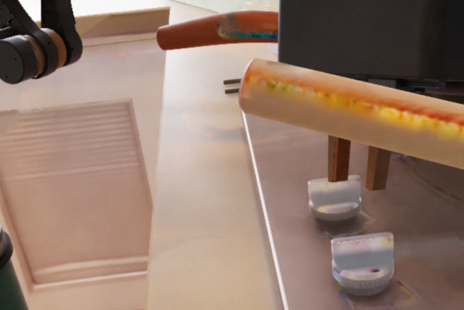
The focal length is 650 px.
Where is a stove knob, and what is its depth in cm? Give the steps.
Position in the image: (356, 262)
Edges: (332, 265), (393, 263)
Size in pixels = √((393 - 332)² + (265 - 263)²) = 61 px
True size ≈ 4.2 cm
Distance = focal length × true size / size in pixels = 650 × 4.2 / 61 = 44.8 cm
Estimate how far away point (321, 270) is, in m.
0.469
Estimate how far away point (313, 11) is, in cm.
43.0
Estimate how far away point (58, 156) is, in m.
1.437
